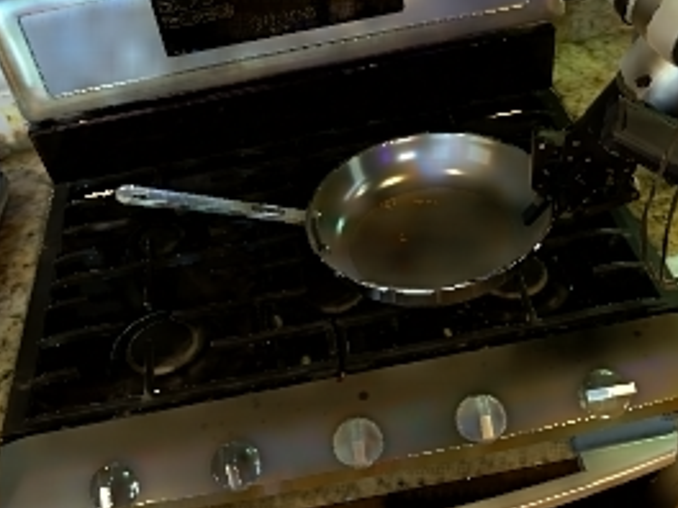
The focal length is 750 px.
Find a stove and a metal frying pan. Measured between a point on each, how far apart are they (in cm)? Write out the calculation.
Stove: at (34, 329), depth ≈ 91.2 cm
Metal frying pan: at (391, 203), depth ≈ 90.6 cm
Offset in the image plane ≈ 45.6 cm
Depth offset = 91.2 - 90.6 = 0.6 cm
Straight-line distance = √(offset in the image plane² + depth offset²) = √(45.6² + 0.6²) = 45.6 cm
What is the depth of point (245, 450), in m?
0.755
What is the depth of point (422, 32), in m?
1.008
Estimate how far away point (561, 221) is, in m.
0.963
